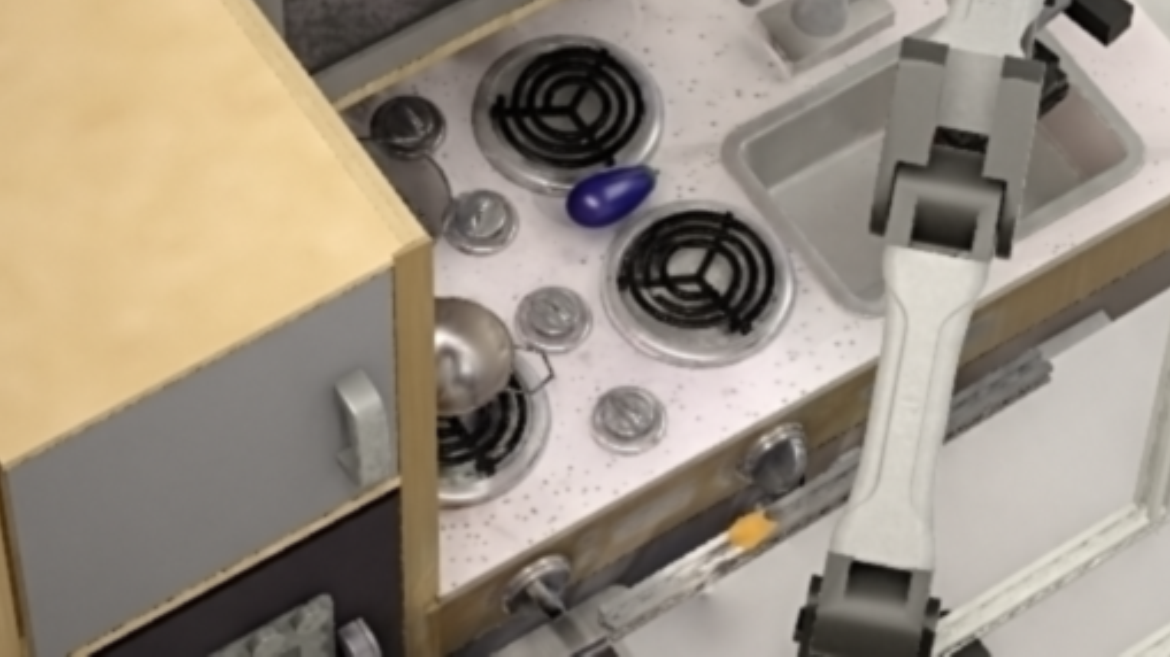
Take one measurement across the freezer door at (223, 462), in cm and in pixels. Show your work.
Actual span ≈ 26.1 cm
Edge pixels: (14, 570), (395, 375)
Apparent span = √((395 - 14)² + (570 - 375)²) = 428 px
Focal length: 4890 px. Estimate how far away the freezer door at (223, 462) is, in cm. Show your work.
Depth = focal length · actual span / apparent span = 4890 · 26.1 / 428 = 298.2 cm
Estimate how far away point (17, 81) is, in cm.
292.6
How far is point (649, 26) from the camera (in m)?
3.49
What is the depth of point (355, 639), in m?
3.17
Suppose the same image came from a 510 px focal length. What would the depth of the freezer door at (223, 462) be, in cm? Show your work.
Depth = focal length · actual span / apparent span = 510 · 26.1 / 428 = 31.1 cm
